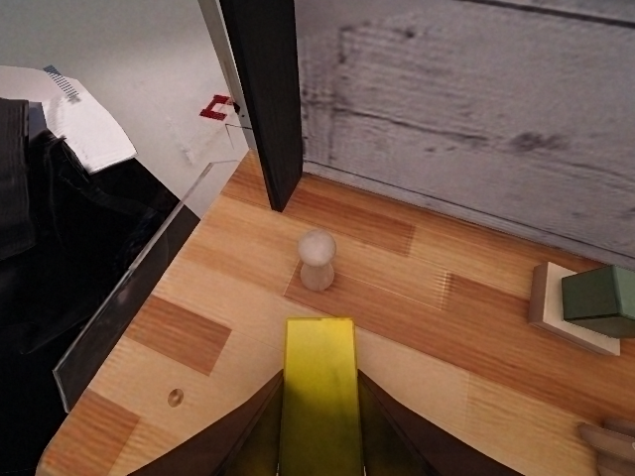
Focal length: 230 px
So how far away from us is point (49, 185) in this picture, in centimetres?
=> The range from the camera to point (49, 185) is 22.8 centimetres.
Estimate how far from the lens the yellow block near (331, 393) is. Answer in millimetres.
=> The depth of the yellow block near (331, 393) is 85 millimetres.
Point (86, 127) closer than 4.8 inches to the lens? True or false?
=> False
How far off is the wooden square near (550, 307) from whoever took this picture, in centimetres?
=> The estimated depth of the wooden square near (550, 307) from the camera is 14.3 centimetres.
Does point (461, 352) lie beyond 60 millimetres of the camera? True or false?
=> True
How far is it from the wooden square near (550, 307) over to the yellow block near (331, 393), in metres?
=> As the crow flies, the wooden square near (550, 307) to the yellow block near (331, 393) is 0.153 metres.
